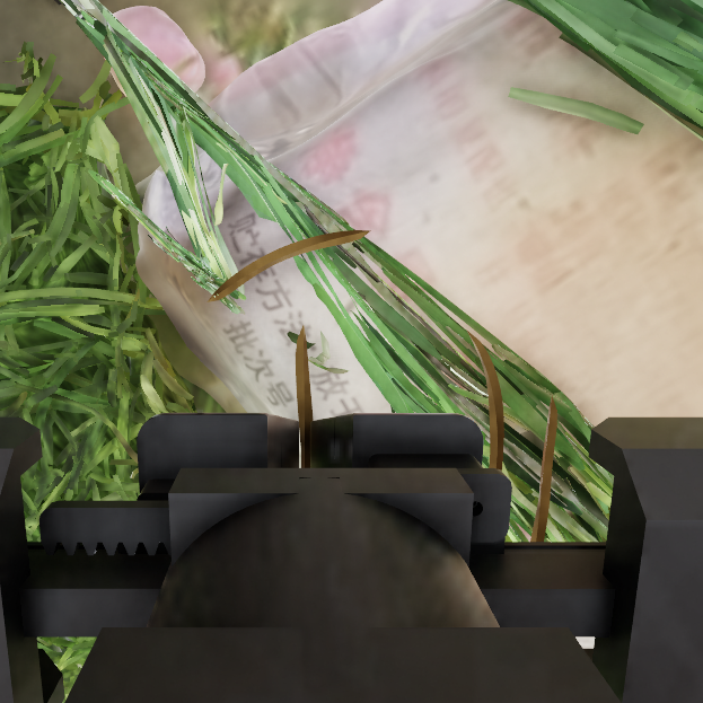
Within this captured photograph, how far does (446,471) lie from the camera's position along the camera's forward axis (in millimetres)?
99

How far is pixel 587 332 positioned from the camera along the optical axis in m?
0.246

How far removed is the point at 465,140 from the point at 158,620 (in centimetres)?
20.8

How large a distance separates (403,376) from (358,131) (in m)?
0.101

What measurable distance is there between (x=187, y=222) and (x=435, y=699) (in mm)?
179

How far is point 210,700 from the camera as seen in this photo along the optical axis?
0.156 ft

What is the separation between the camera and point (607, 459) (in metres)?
0.111

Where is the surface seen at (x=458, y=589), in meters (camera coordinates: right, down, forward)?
(0.013, 0.031, 0.076)

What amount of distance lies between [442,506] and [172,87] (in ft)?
0.631

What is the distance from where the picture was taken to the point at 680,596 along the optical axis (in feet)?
0.339

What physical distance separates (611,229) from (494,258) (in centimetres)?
4.7

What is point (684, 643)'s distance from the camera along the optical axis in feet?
0.346

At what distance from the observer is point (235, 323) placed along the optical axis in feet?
0.747

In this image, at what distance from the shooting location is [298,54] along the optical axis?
35.7 centimetres

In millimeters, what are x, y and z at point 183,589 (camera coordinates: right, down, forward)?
(-24, 32, 74)

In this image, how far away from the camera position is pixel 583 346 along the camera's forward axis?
24.7 centimetres

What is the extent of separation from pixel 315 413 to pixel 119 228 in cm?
16.2

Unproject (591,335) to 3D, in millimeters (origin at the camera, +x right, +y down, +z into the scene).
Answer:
(97, -7, 246)
